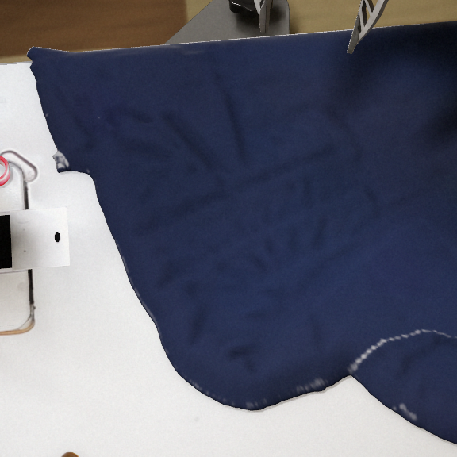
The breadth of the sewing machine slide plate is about 5 centimeters.
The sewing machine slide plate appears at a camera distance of 238 centimeters.
